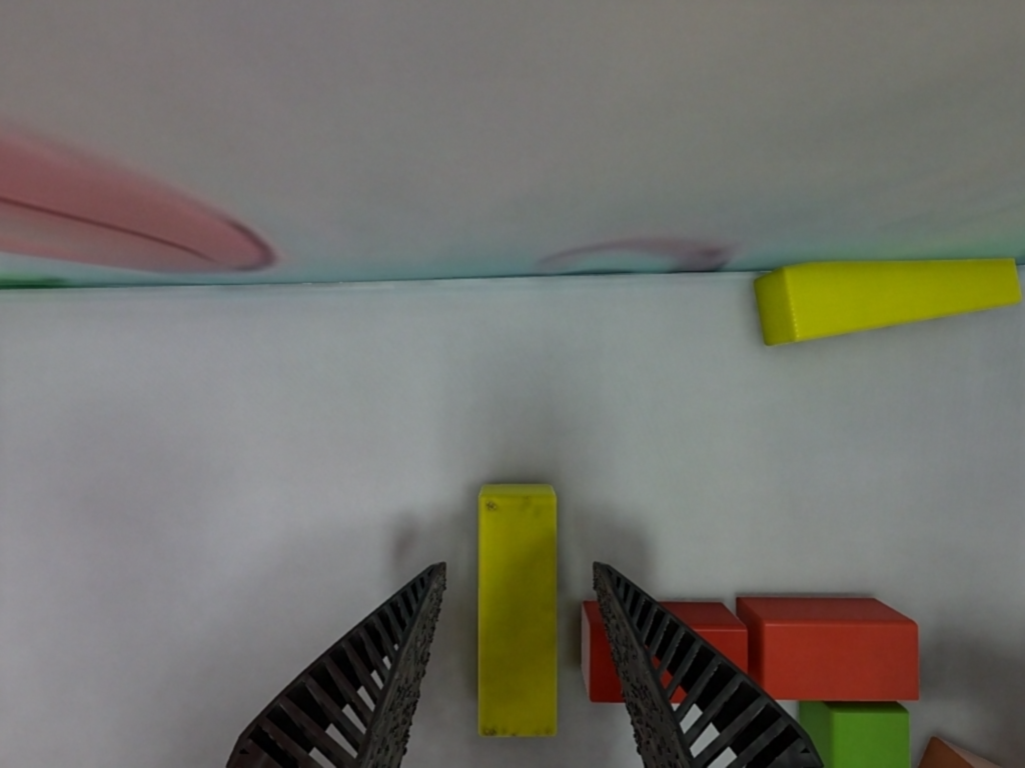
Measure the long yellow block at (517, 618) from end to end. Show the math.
Physical span ~ 9.4 cm
Edges: (517, 484), (517, 735)
Span in the image = 735 - 484 = 251 px
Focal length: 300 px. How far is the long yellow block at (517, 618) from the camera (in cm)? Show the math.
Depth = focal length * physical span / span in the image = 300 * 9.4 / 251 = 11.2 cm
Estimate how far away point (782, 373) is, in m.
0.132
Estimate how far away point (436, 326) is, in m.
0.132
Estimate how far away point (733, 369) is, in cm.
13.2
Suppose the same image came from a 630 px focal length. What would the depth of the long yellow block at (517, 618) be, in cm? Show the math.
Depth = focal length * physical span / span in the image = 630 * 9.4 / 251 = 23.6 cm
